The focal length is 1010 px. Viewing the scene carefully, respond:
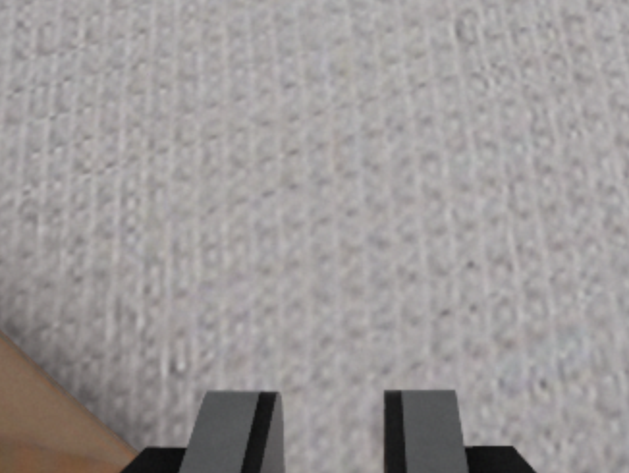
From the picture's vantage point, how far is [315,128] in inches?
11.50

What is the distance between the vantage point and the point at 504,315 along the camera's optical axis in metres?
0.259

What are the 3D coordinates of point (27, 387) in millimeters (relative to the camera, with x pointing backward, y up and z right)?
(-245, -34, -66)

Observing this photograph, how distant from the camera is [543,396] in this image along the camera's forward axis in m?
0.250

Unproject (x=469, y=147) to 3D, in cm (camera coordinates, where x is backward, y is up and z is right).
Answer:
(-27.9, 2.5, 4.3)

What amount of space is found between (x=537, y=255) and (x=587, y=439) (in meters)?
0.047

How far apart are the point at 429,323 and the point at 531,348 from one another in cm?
2.7

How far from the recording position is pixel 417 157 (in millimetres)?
282

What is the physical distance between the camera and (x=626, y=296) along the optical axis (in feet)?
0.834

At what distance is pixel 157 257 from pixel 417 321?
76mm

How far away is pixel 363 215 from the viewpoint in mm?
278

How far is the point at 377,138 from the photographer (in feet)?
0.940

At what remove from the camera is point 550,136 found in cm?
27.5

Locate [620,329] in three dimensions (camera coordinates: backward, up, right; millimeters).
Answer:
(-252, -23, 76)

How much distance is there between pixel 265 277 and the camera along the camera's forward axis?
0.912 ft

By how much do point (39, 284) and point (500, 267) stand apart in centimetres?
12.8
